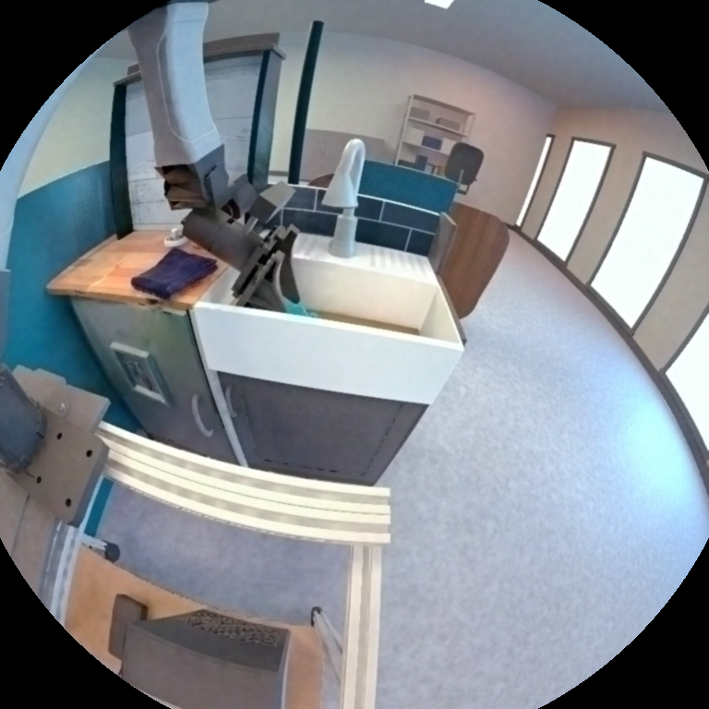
[INFO] the purple towel at (x=175, y=273) depth value (centimetres): 31.7
[INFO] the grey-green cabinet door at (x=161, y=402) camera range (centimetres): 43.9
[INFO] the spot at (x=547, y=335) observed depth (centimetres): 152.1
[INFO] farther from lens, the spot at (x=77, y=233) or the spot at (x=260, y=476): spot at (x=77, y=233)
[INFO] straight-line distance the purple towel at (x=175, y=273) to the grey-green cabinet door at (x=161, y=402) (centimetres): 27.1
